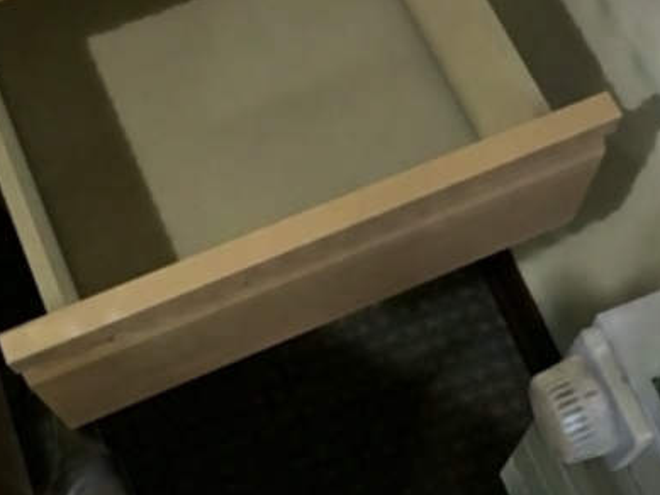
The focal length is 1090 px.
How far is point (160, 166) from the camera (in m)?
0.783
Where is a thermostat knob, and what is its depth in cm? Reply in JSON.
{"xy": [572, 417], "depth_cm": 65.8}
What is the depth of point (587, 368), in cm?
67.0
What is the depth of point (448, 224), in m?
0.689
